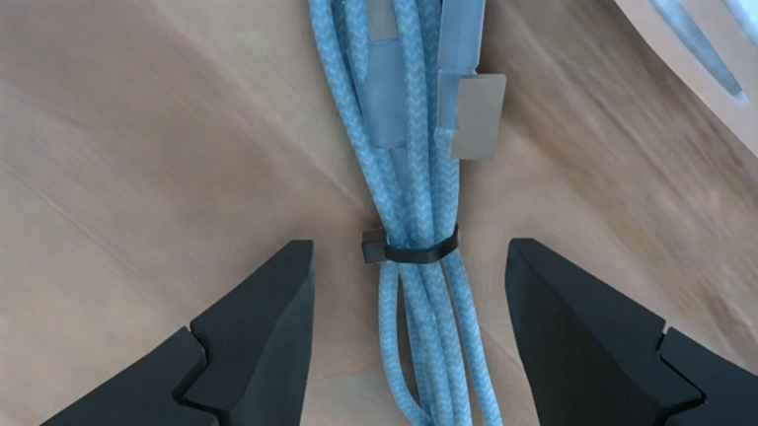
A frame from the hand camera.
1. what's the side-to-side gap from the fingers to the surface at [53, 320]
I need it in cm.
7 cm to the left
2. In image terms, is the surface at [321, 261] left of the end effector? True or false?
true
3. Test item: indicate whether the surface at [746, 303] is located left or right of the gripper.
right
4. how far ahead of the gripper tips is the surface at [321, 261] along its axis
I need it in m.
0.01 m
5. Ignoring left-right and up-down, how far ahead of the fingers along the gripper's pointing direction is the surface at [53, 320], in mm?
7 mm
